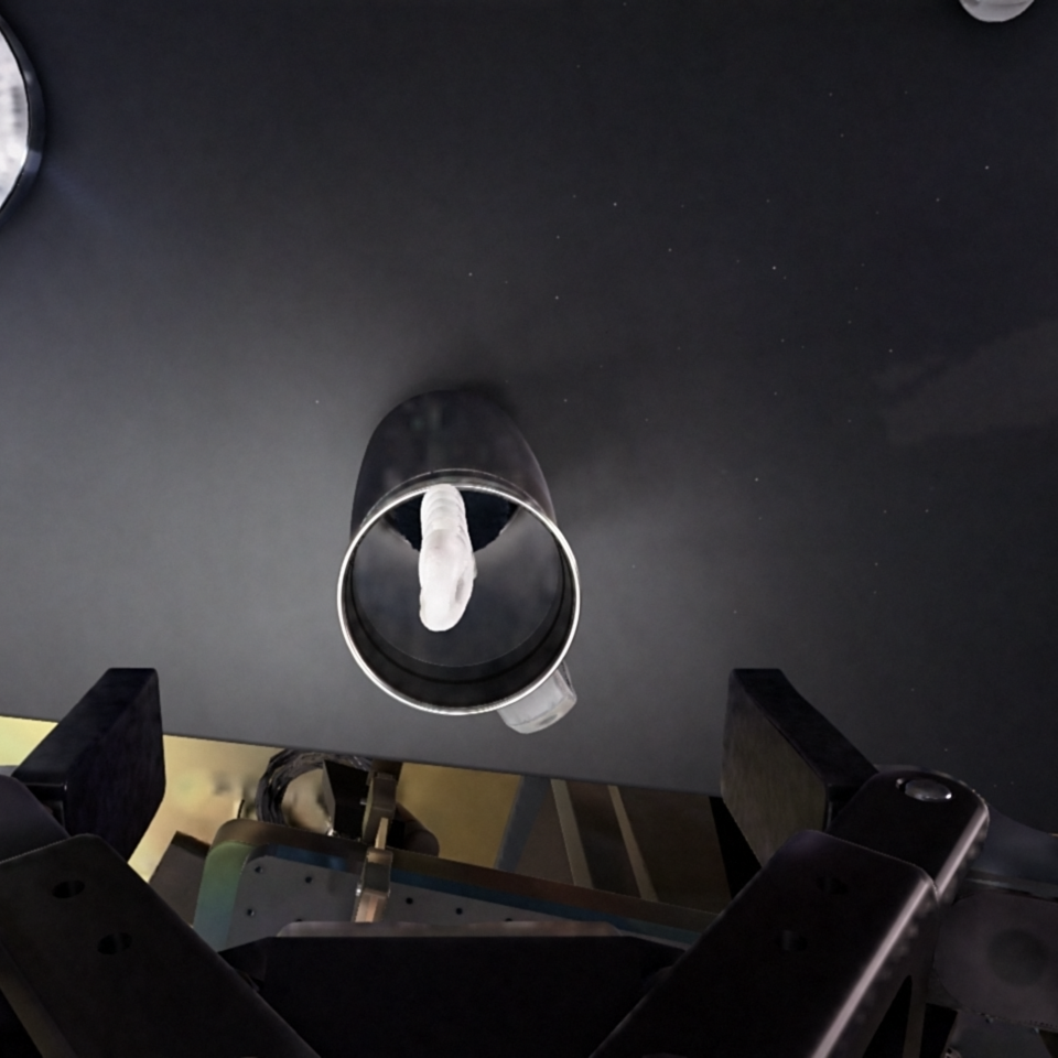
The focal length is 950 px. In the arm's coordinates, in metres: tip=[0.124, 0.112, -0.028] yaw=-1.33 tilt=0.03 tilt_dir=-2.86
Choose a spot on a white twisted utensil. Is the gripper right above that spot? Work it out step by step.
White twisted utensil: pixel (445, 573)
Where the gripper would land: (440, 605)
Error right in the image ≈ 0.002 m
Error up in the image ≈ 0.007 m
Image right, in the arm's axes = (cos(yaw), sin(yaw)) = (cos(-1.33), sin(-1.33)) = (0.238, -0.971)
Image up, in the arm's axes = (-sin(yaw), cos(yaw)) = (0.971, 0.238)
Move = error right × image right + error up × image up = 0.002 × (0.238, -0.971) + 0.007 × (0.971, 0.238) = (0.007, 0.000) m
Goal = tip + move = (0.124, 0.112) + (0.007, 0.000) = (0.131, 0.112) m
Length of the move = √(0.007² + 0.000²) = 0.007 m
Lined up (within 0.02 m)? 0.007 < 0.02, so yes
